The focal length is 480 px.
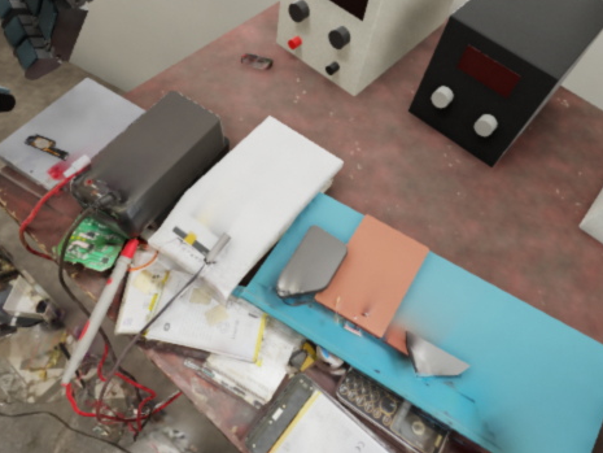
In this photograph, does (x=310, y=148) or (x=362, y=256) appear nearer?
(x=362, y=256)

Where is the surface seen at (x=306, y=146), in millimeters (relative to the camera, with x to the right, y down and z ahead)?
(5, -80, 475)

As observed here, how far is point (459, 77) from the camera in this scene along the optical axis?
0.501 meters

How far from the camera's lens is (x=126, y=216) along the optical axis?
0.402 m

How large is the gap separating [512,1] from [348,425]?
441 millimetres

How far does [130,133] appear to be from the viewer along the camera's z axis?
1.440 feet

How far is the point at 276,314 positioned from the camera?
413mm

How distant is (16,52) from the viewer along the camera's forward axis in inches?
16.36

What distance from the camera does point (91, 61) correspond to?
1499 millimetres

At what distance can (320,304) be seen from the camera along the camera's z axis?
1.367 feet

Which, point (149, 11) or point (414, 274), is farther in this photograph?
point (149, 11)

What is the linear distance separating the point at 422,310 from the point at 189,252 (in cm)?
20.7

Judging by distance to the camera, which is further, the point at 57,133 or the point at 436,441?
the point at 57,133

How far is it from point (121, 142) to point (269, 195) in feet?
0.470

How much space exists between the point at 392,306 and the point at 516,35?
289mm

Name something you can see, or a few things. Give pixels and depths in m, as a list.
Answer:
- light blue slab [541, 367]: 0.396 m
- orange rectangular plate [394, 257]: 0.429 m
- white rectangular package [244, 196]: 0.437 m
- black box [497, 57]: 0.460 m

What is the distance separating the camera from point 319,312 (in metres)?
0.414

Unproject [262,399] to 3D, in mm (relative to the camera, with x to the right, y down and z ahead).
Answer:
(-32, 142, 394)
